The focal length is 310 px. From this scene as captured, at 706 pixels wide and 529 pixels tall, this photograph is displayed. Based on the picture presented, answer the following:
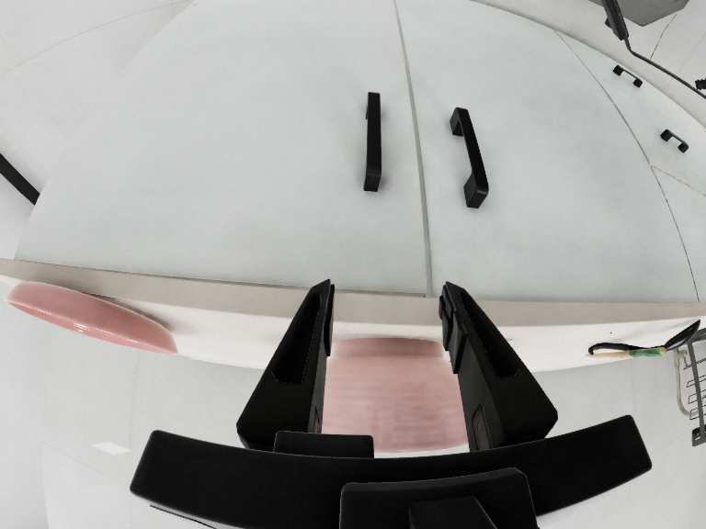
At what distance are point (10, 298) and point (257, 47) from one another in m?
0.37

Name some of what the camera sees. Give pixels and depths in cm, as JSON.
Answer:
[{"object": "drawer", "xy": [618, 77], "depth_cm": 43.1}, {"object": "pink plate", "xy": [96, 311], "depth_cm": 15.1}, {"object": "dark gray rack", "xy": [691, 353], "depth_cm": 30.8}, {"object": "wooden chopstick", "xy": [636, 353], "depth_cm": 22.7}]

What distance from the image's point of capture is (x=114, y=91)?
0.28 m

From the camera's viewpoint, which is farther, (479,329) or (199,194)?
(199,194)

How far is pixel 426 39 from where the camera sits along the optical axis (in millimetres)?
344

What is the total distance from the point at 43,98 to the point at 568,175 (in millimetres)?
1650

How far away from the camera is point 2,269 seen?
0.16 meters

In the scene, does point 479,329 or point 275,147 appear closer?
point 479,329

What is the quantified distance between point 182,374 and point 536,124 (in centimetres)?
87.5

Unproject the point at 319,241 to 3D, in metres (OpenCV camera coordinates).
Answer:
(-0.022, -0.015, 0.206)

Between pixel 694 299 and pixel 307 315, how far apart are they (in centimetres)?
46.0

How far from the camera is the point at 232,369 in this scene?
27.50 inches

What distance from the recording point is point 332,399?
18.3 centimetres

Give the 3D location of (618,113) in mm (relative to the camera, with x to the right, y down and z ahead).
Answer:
(452, -258, 348)

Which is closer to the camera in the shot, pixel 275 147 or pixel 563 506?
pixel 563 506

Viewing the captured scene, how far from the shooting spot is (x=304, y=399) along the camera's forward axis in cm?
6.9

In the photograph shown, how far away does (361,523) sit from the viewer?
0.03m

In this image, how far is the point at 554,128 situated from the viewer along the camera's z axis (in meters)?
0.29
